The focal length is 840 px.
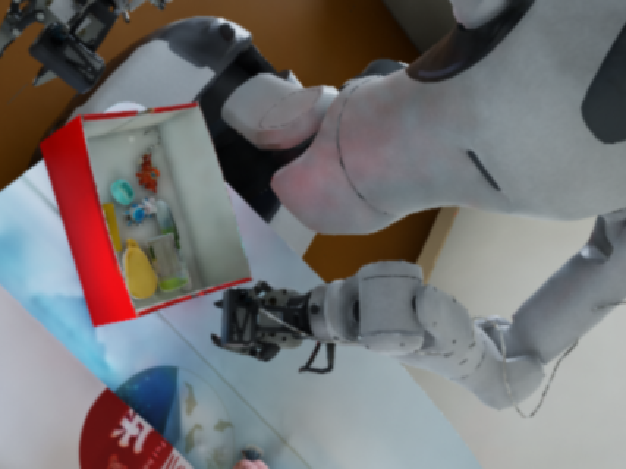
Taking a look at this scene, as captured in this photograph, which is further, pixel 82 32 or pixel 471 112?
pixel 471 112

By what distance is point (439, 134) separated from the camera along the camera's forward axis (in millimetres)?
1084

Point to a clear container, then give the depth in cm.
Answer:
(169, 251), 119.7 cm

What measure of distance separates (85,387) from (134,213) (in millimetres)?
253

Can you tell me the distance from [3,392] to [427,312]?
0.53 metres

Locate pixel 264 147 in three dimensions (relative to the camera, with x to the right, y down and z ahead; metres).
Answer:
(-0.084, -0.151, 1.457)

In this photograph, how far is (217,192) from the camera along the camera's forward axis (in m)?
1.23

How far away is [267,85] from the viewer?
1.65 metres

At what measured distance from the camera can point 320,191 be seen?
1.32m

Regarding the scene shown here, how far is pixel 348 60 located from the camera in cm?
282.8

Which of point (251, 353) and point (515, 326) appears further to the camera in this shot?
point (515, 326)

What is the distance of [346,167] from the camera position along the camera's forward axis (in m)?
1.28

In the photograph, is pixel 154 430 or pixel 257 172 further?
pixel 257 172

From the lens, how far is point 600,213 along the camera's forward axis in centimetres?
106.4

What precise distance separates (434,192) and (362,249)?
1469mm

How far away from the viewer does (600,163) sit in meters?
1.00

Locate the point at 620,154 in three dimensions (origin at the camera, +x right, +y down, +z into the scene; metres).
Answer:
(0.363, -0.094, 1.001)

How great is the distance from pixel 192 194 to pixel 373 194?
27.2 cm
